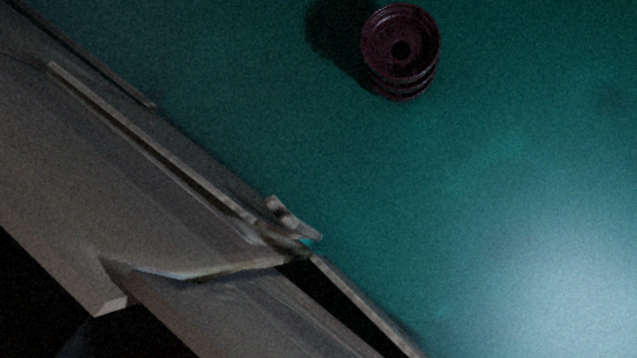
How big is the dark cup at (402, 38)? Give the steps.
True size ≈ 6.1 cm
Opposite edges: (372, 70), (428, 13)
Apparent size = √((428 - 372)² + (70 - 13)²) = 80 px
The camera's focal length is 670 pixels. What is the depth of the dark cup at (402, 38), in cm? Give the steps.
Distance = focal length × true size / apparent size = 670 × 6.1 / 80 = 51.1 cm
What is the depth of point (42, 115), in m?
0.303
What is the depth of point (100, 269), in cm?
19.0
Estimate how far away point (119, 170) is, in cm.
31.4
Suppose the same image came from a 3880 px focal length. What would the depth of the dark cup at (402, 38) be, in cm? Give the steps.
Distance = focal length × true size / apparent size = 3880 × 6.1 / 80 = 295.9 cm
